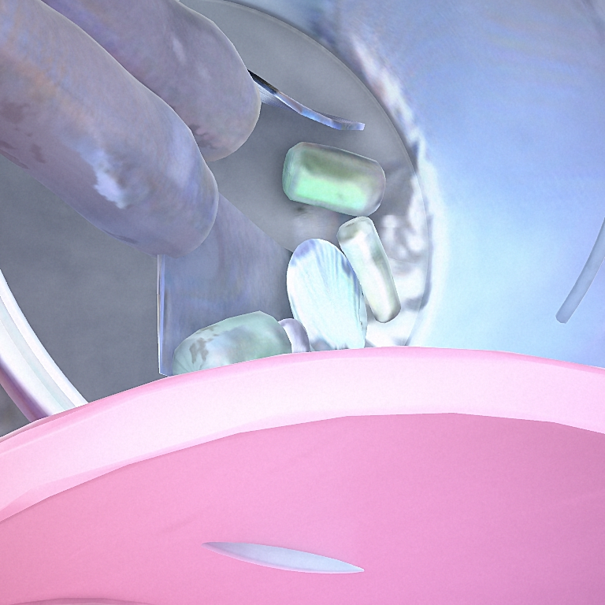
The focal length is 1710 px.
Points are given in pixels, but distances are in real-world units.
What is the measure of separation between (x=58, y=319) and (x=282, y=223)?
0.242 ft

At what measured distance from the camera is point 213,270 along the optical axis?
1.430ft

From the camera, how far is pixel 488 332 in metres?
0.470

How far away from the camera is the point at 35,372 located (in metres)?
0.356

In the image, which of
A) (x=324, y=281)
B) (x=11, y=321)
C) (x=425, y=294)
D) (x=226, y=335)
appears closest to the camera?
(x=11, y=321)

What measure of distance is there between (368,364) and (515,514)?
7.8 centimetres

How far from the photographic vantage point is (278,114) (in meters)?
0.515

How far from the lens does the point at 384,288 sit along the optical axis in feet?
1.666

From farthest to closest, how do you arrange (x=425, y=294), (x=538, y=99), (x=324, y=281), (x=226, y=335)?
(x=425, y=294)
(x=324, y=281)
(x=538, y=99)
(x=226, y=335)

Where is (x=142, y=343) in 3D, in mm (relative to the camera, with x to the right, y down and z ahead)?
(-46, 12, 492)

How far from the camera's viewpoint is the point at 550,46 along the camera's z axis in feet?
1.455

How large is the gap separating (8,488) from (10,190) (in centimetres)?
27.3

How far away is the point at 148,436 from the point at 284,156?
0.292 m

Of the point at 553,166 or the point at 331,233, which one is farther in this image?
the point at 331,233

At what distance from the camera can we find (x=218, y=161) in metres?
0.507

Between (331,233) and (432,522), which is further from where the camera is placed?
(331,233)

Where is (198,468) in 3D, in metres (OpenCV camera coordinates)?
(-0.016, 0.025, 0.257)

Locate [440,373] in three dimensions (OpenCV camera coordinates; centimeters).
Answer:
(2.0, 1.0, 24.3)

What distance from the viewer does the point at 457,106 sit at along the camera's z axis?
1.606ft

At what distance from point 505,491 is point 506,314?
17.6 centimetres

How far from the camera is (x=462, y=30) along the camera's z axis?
0.467 meters

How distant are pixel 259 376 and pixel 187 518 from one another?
0.100 m

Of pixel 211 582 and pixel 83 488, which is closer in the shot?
pixel 83 488
